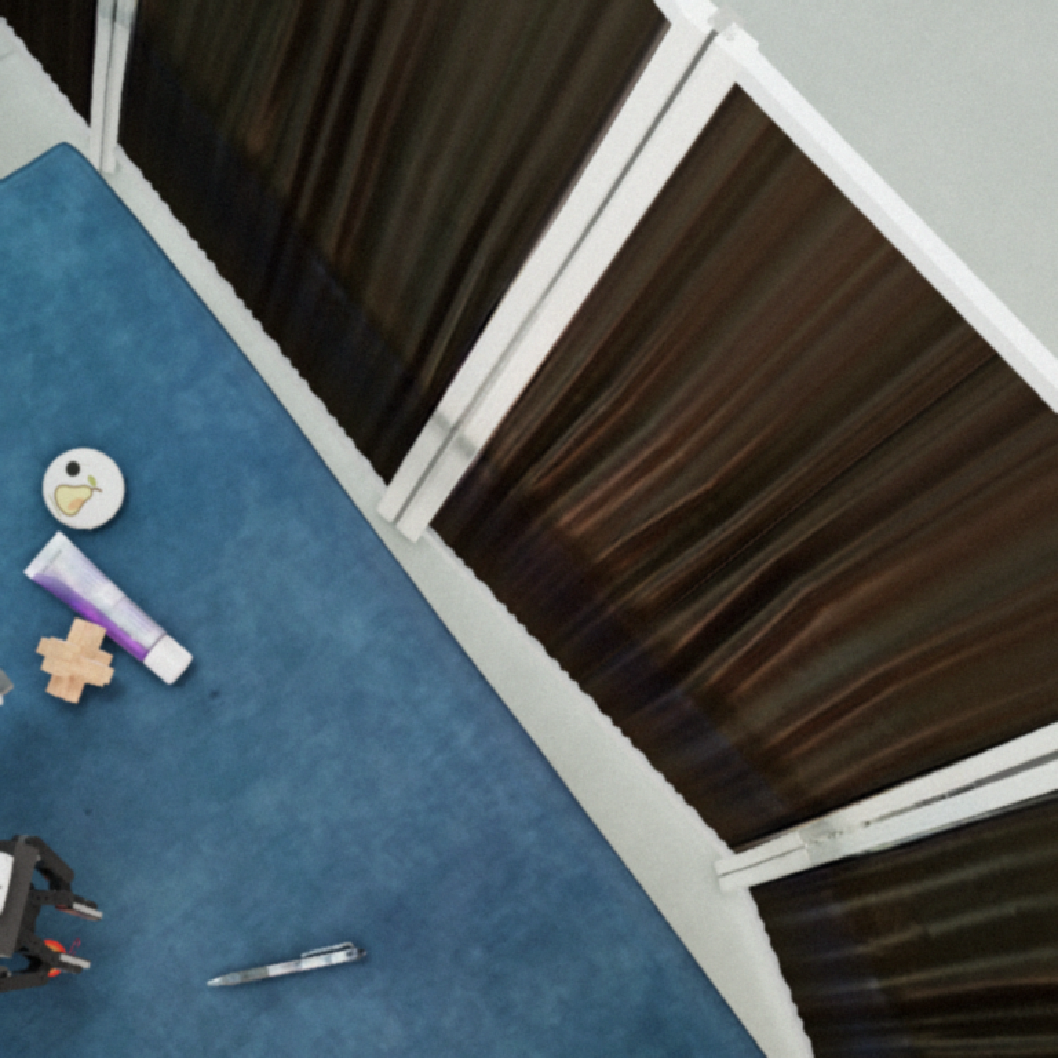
Input: Wider than 0.1 m? I mean the white round disc at 92,480.
Output: No.
Input: How far into the scene is the light wooden cross-shaped puzzle at 83,660, counting from the camera? (in meters)
Output: Roughly 2.79 m.
